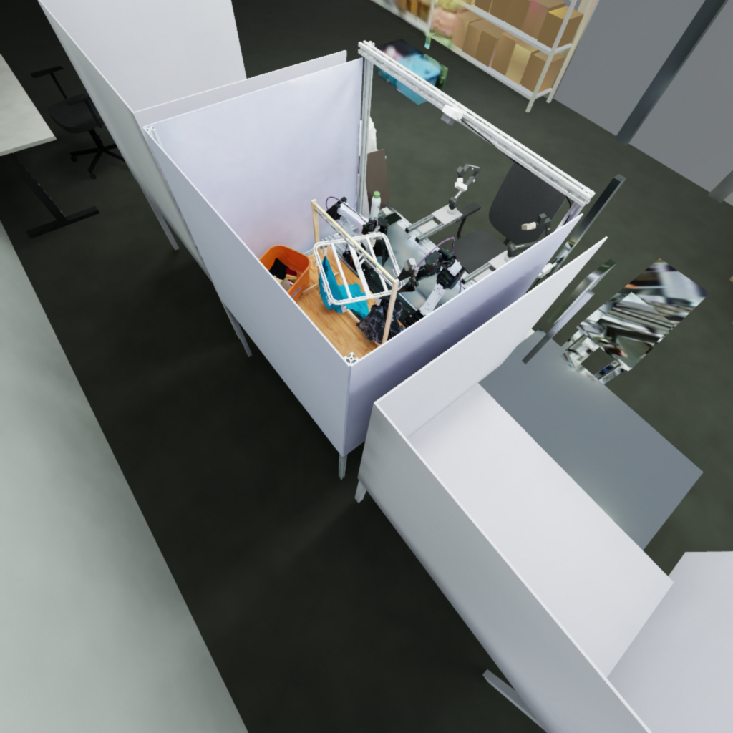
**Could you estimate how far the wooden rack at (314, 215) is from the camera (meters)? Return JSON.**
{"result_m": 1.77}

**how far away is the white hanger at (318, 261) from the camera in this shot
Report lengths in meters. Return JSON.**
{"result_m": 1.67}

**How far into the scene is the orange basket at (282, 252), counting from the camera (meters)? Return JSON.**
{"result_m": 2.19}

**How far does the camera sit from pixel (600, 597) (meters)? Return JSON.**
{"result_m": 1.56}

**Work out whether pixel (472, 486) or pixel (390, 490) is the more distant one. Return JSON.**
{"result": "pixel (472, 486)"}

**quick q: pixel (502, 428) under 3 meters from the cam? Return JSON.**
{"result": true}

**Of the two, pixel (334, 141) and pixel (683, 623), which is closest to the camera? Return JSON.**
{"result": "pixel (683, 623)"}

